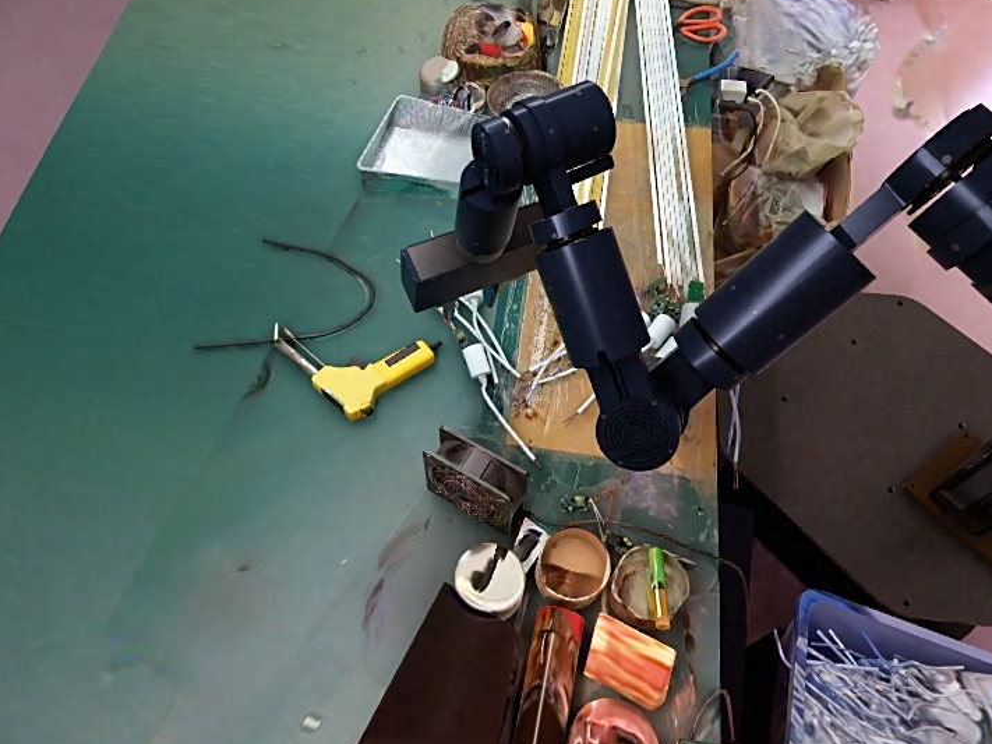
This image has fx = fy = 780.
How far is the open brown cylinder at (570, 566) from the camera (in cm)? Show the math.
True size ~ 8.0 cm
Edge pixels: (540, 551), (605, 584)
Apparent size = sqrt((605 - 540)**2 + (584 - 551)**2) = 73 px
Distance = focal length * true size / apparent size = 780 * 8.0 / 73 = 85.5 cm
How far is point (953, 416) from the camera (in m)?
1.393
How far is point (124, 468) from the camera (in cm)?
102.3
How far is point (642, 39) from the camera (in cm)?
137.9
